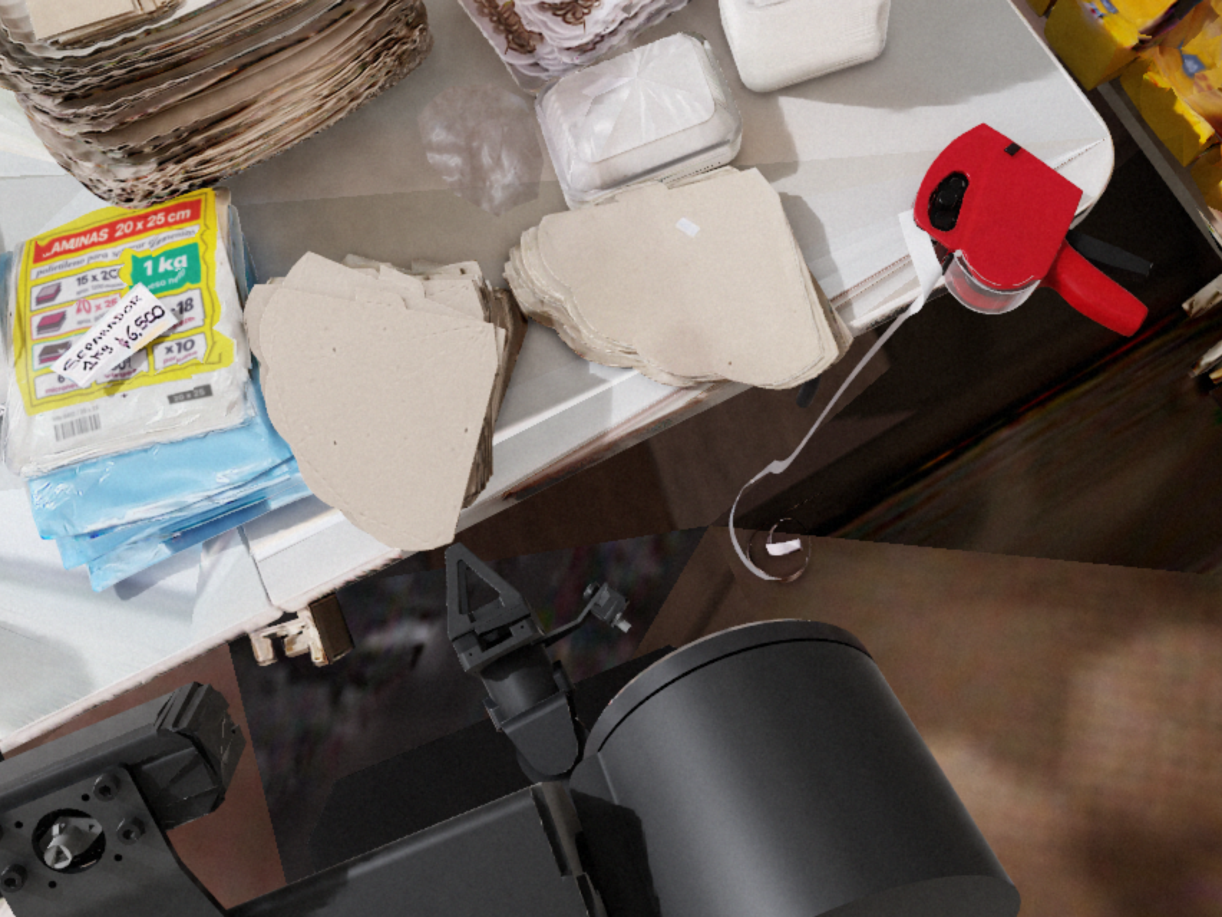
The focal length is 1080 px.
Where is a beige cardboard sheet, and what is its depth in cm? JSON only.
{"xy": [389, 399], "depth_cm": 95.5}
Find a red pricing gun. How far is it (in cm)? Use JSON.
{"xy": [1007, 208], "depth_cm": 98.6}
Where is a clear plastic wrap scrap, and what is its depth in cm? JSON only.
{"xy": [508, 152], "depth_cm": 110.5}
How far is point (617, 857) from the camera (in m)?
0.365
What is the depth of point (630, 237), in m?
1.030
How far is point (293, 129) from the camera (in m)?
1.028
